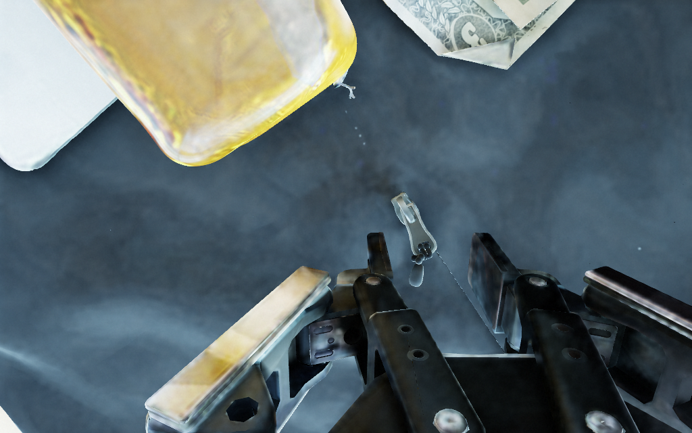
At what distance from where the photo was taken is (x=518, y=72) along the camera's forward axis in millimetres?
168

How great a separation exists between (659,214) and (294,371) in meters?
0.166

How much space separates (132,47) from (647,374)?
15.8cm

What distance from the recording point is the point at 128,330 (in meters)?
0.200

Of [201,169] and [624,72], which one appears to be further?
[201,169]

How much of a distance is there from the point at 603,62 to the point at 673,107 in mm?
31

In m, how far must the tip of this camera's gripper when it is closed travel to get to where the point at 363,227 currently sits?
0.032

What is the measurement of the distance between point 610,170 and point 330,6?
0.446 feet

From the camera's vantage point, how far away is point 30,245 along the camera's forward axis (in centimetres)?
18.6

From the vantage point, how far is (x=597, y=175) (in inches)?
6.93

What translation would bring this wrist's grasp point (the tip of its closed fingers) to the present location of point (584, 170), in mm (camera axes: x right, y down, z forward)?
(66, -35, 5)

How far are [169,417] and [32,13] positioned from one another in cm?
16.2

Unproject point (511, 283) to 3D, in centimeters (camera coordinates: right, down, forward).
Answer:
(5.2, 2.1, 13.2)

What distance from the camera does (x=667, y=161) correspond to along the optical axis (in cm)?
16.7

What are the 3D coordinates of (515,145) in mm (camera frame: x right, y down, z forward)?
(72, -30, 178)

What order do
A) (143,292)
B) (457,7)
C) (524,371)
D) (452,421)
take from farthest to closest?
(143,292), (457,7), (524,371), (452,421)

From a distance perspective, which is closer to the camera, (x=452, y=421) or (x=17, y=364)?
(x=452, y=421)

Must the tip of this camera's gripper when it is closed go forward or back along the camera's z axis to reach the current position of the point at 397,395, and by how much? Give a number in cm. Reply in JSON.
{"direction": "back", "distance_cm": 9.0}

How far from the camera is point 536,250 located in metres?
0.192

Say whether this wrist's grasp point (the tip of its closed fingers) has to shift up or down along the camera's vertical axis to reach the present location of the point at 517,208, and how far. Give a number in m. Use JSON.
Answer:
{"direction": "up", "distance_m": 0.019}

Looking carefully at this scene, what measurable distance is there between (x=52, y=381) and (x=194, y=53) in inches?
7.55

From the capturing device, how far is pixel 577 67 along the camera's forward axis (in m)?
0.163

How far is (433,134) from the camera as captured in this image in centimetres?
17.7

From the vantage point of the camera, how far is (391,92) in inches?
6.85

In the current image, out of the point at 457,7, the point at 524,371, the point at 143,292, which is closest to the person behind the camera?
the point at 524,371

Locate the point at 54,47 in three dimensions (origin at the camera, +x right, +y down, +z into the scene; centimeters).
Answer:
(-11.1, -6.4, 16.0)

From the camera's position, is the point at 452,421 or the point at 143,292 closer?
the point at 452,421
